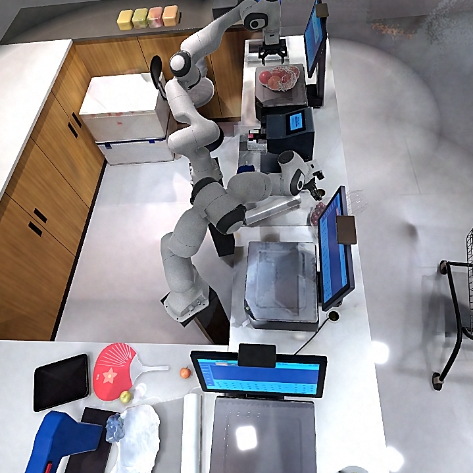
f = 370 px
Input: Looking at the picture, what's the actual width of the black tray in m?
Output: About 0.24 m across.
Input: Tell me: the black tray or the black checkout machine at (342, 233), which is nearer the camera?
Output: That would be the black checkout machine.
